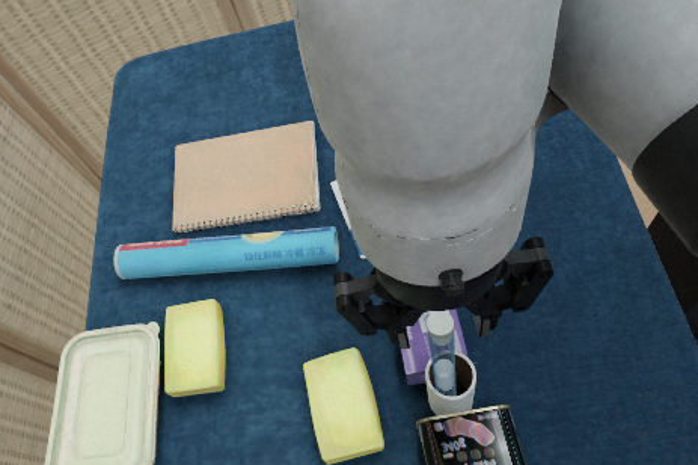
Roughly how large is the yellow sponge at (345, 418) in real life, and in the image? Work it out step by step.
Physical span ≈ 11.1 cm
Opposite edges: (330, 355), (355, 458)
Span in pixels = sqrt((355 - 330)^2 + (458 - 355)^2) = 106 px
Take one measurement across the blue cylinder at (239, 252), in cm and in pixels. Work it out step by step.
Physical span ≈ 29.9 cm
Opposite edges: (113, 263), (339, 244)
Span in pixels = sqrt((339 - 113)^2 + (263 - 244)^2) = 227 px
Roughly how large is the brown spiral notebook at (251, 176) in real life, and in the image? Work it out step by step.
Physical span ≈ 21.0 cm
Opposite edges: (173, 189), (316, 166)
Span in pixels = sqrt((316 - 173)^2 + (189 - 166)^2) = 145 px
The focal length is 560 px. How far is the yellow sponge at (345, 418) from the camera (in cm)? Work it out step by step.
Distance from the camera = focal length * physical span / span in pixels = 560 * 11.1 / 106 = 58.6 cm
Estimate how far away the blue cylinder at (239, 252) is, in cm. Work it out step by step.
Distance from the camera = focal length * physical span / span in pixels = 560 * 29.9 / 227 = 73.8 cm
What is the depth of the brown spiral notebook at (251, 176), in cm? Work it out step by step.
Distance from the camera = focal length * physical span / span in pixels = 560 * 21.0 / 145 = 81.1 cm
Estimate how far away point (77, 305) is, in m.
1.31
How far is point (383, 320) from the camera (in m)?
0.40
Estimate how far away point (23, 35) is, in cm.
109.1
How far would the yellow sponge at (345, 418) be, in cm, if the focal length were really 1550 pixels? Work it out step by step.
Distance from the camera = focal length * physical span / span in pixels = 1550 * 11.1 / 106 = 162.3 cm
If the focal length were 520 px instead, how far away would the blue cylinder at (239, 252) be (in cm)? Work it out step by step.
Distance from the camera = focal length * physical span / span in pixels = 520 * 29.9 / 227 = 68.5 cm
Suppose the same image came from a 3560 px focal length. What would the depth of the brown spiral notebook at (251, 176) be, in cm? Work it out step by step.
Distance from the camera = focal length * physical span / span in pixels = 3560 * 21.0 / 145 = 515.6 cm
